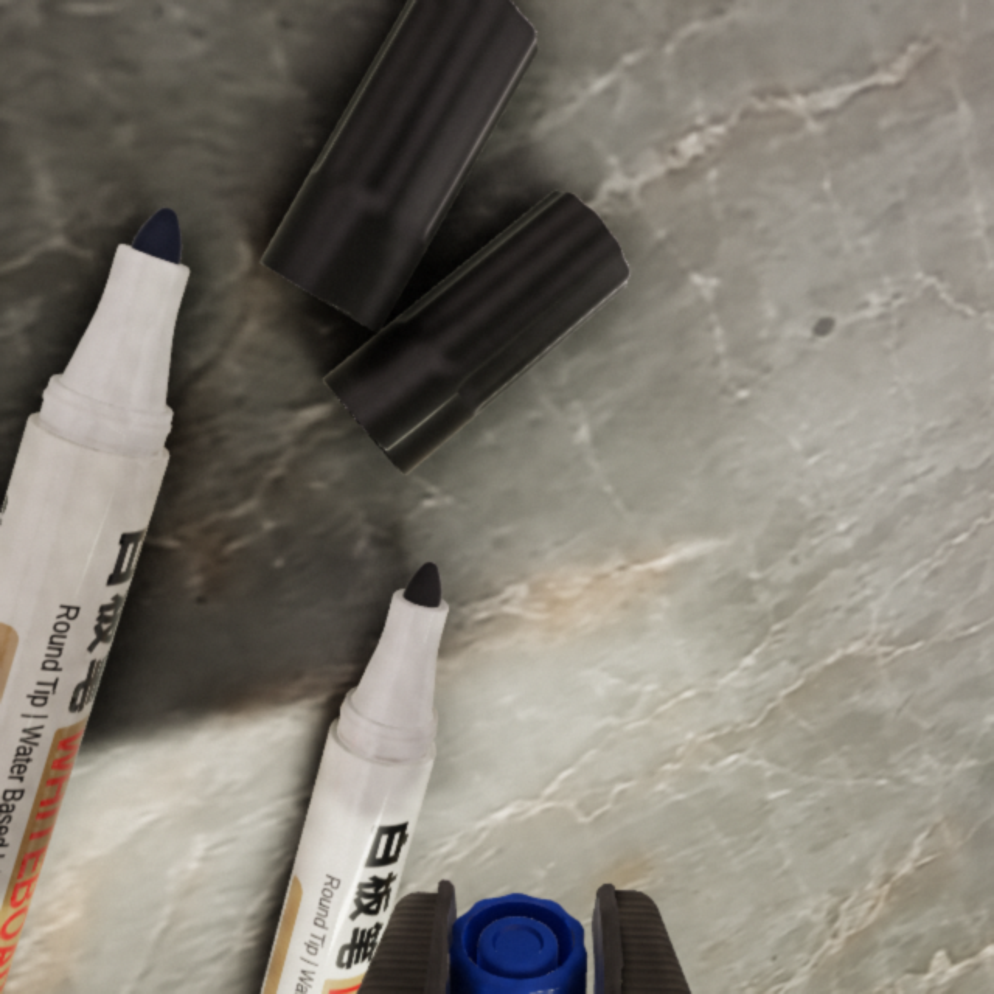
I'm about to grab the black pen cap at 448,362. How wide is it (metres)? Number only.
0.014
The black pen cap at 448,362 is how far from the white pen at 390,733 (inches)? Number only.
1.7
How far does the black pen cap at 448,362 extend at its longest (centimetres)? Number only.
3.4
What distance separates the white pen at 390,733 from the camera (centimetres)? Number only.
10.9
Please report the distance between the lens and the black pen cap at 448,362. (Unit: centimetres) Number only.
9.7
